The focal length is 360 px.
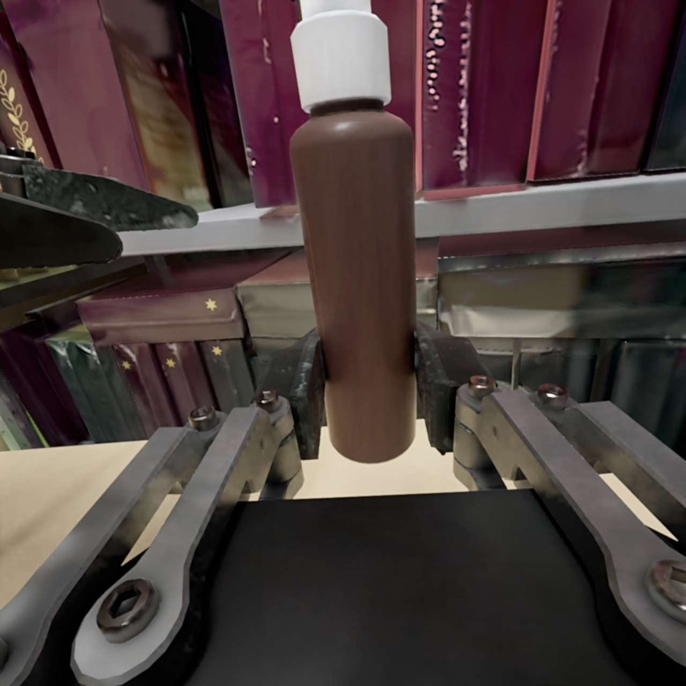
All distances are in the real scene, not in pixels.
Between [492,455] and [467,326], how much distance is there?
0.321 m

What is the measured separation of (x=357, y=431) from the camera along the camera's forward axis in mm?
124

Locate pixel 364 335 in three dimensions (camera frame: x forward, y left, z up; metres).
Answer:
(0.108, -0.007, 0.002)

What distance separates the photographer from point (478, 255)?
1.103 feet

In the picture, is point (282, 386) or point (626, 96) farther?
point (626, 96)

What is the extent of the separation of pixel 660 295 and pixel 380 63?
34.7 cm

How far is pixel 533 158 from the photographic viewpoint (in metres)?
0.284

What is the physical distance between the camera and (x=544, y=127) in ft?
0.881

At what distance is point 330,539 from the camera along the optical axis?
49mm

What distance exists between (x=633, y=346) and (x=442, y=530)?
0.378 meters

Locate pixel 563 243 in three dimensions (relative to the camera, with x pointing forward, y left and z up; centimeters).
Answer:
(33.4, -20.5, 9.3)

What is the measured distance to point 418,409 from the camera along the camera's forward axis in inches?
17.16

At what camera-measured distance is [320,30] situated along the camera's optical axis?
0.263 feet

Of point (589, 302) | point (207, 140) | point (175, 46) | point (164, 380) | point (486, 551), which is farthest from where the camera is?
point (164, 380)

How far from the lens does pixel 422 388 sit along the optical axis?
10.3 cm

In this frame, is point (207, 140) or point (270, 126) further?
point (207, 140)

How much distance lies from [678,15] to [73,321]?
821mm

